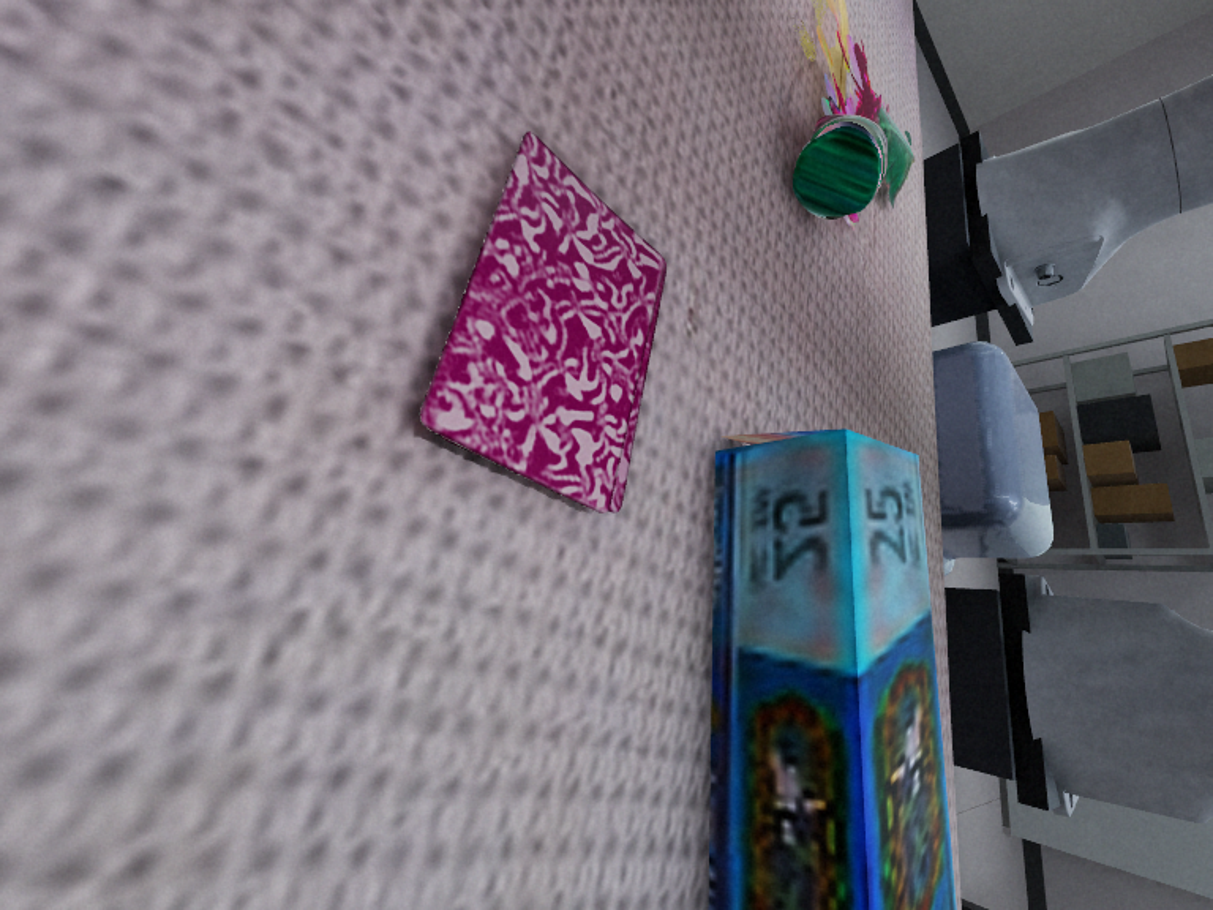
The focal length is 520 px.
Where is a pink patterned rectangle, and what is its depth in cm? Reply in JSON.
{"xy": [577, 274], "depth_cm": 14.0}
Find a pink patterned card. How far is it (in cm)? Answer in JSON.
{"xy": [635, 409], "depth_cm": 15.1}
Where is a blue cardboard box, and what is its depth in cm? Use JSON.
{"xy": [820, 798], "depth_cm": 13.2}
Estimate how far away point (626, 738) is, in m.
0.137
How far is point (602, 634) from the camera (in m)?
0.136
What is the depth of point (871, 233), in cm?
33.0
